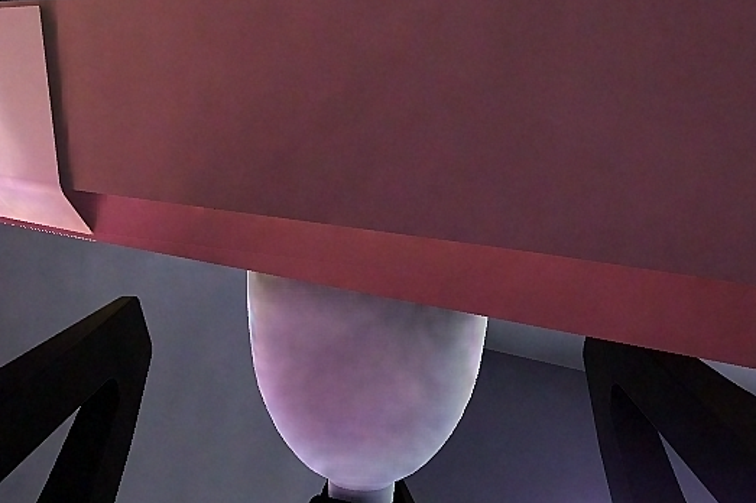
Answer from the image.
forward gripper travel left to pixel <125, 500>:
0.083 m
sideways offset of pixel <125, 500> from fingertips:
Left 0.116 m
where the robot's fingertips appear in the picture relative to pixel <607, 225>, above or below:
Below
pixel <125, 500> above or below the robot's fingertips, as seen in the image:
Below
